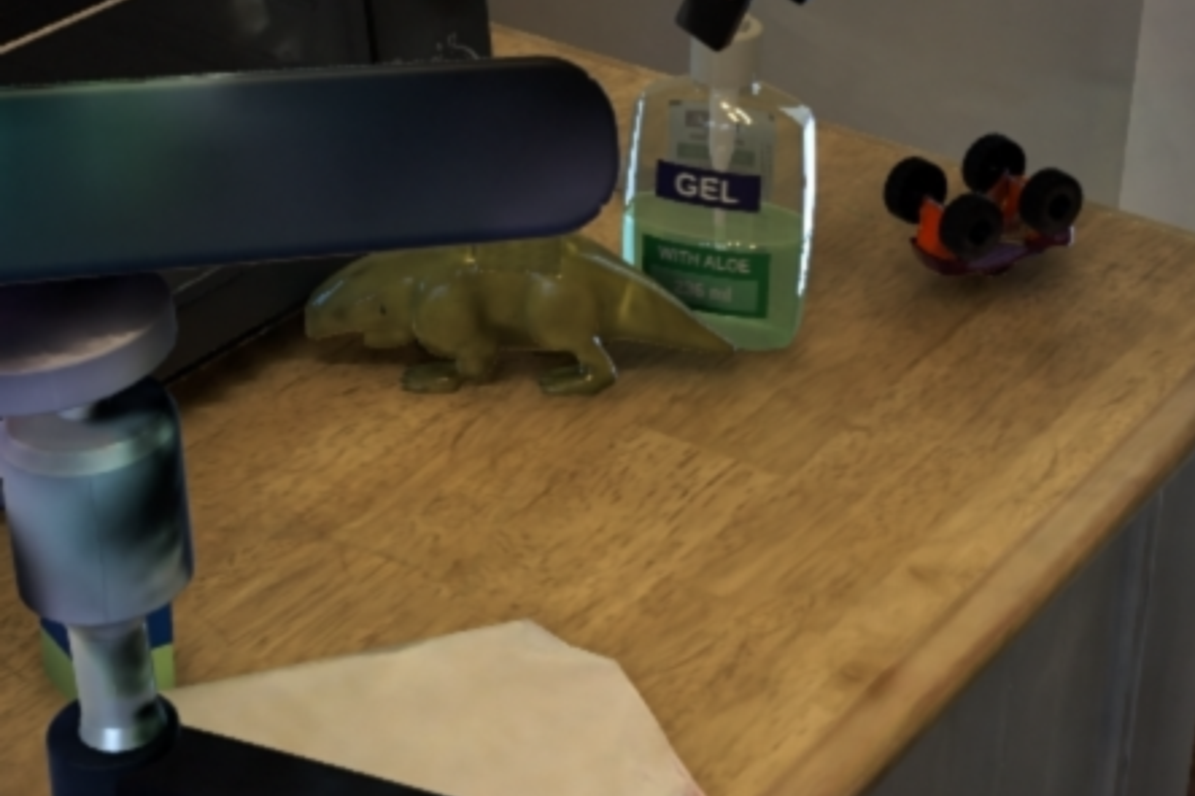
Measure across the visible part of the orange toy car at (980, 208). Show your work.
Physical span ~ 6.8 cm
Edges: (919, 225), (1078, 181)
Span in pixels = sqrt((1078 - 919)**2 + (225 - 181)**2) = 165 px
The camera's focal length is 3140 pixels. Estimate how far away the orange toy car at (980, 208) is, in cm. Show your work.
Distance from the camera = focal length * physical span / span in pixels = 3140 * 6.8 / 165 = 129.4 cm
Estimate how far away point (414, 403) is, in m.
1.205
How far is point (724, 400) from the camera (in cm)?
122.2
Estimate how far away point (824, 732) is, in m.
1.037
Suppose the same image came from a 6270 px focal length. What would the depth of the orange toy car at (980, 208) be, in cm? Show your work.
Distance from the camera = focal length * physical span / span in pixels = 6270 * 6.8 / 165 = 258.4 cm
